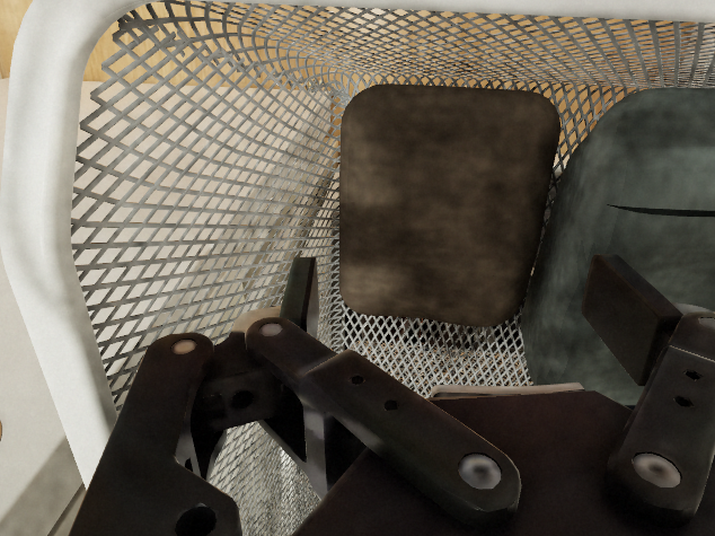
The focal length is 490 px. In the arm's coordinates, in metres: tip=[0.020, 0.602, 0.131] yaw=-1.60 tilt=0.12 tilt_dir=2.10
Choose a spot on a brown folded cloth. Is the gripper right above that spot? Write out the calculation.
Brown folded cloth: pixel (483, 202)
Spot straight below the gripper: (439, 223)
Offset right in the picture ~ 0.018 m
Offset up in the picture ~ 0.008 m
Picture right, in the arm's axes = (cos(yaw), sin(yaw)) = (cos(-1.60), sin(-1.60)) = (-0.029, -1.000)
Picture up, in the arm's axes = (-sin(yaw), cos(yaw)) = (1.000, -0.029)
Move = offset right * picture right + offset up * picture up = 0.018 * (-0.029, -1.000) + 0.008 * (1.000, -0.029) = (0.007, -0.018) m
Goal = tip + move = (0.020, 0.602) + (0.007, -0.018) = (0.027, 0.584) m
Length of the move = sqrt(0.007**2 + (-0.018)**2) = 0.019 m
Lined up (within 0.02 m)? 0.019 < 0.02, so yes
